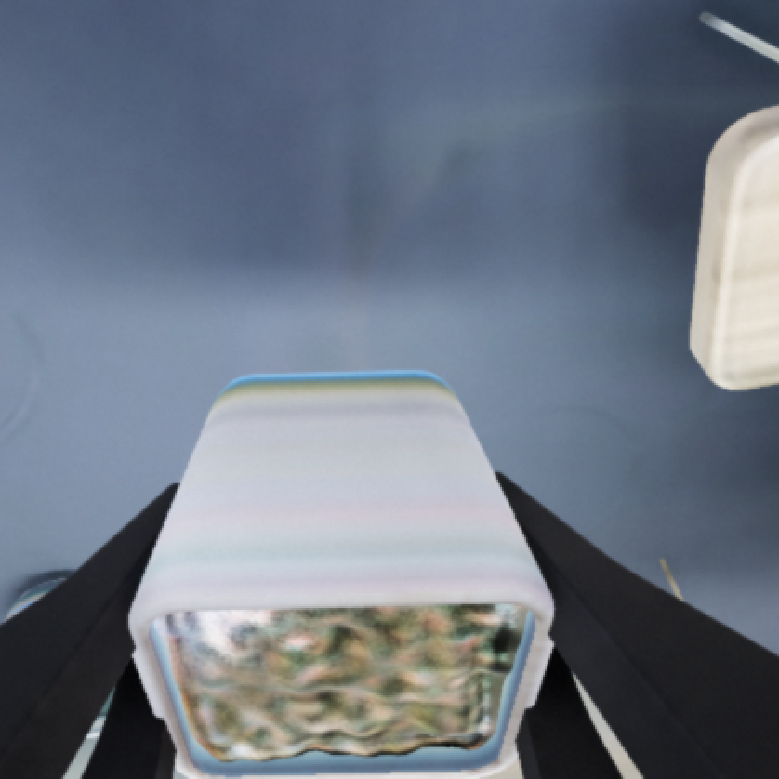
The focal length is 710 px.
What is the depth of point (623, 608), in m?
0.07
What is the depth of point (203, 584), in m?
0.08
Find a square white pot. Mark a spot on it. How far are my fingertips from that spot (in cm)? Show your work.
Where the fingertips would meet: pixel (336, 507), depth ~ 11.4 cm
Square white pot: pixel (320, 512), depth ~ 8.6 cm
Ahead = object depth - fingertip depth = 8.6 - 11.4 = -2.8 cm
Right of the fingertips ~ -0.2 cm
Down from the fingertips ~ -0.6 cm
Straight-line distance = sqrt(ahead**2 + right**2 + down**2) = sqrt((-2.8)**2 + (-0.2)**2 + (-0.6)**2) = 2.9 cm
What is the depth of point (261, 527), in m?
0.08
